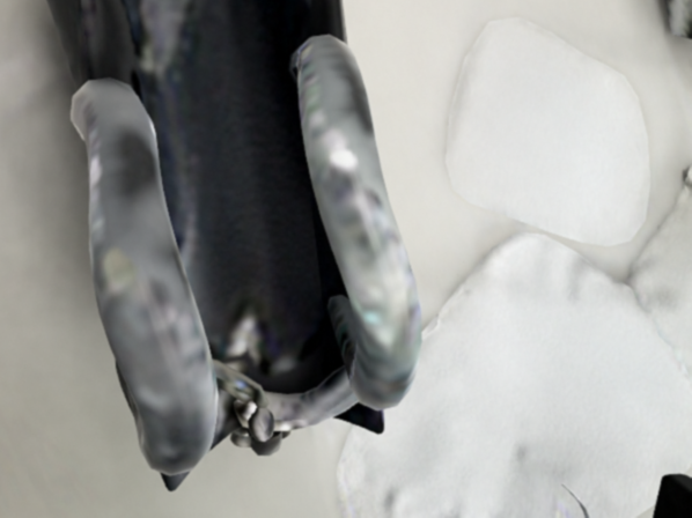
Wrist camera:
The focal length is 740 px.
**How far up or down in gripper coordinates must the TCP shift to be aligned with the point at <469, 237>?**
9.4 cm down

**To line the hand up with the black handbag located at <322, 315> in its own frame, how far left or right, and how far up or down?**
0.4 cm right, then 5.9 cm down

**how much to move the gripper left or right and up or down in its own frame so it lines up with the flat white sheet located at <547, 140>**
13.3 cm right, then 4.0 cm down

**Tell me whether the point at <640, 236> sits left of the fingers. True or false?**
false

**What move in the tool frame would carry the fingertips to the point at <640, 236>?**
20.1 cm right, then 10.4 cm down, then 32.6 cm forward

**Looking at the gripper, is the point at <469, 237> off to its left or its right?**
right

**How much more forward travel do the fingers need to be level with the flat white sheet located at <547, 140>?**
31.5 cm

